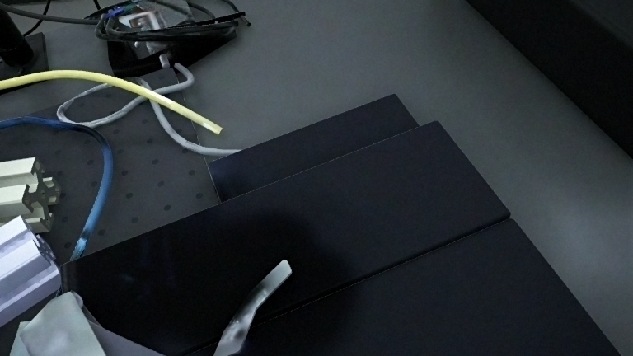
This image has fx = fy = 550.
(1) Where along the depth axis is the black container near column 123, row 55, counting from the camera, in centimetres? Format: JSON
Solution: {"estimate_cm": 54.0}
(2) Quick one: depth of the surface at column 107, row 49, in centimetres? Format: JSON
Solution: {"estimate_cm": 56.8}
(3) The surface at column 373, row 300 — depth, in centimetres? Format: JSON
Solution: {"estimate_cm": 29.9}
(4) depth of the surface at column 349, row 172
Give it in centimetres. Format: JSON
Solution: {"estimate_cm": 35.3}
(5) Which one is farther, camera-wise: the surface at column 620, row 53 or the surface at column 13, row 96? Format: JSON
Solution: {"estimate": "surface at column 13, row 96"}
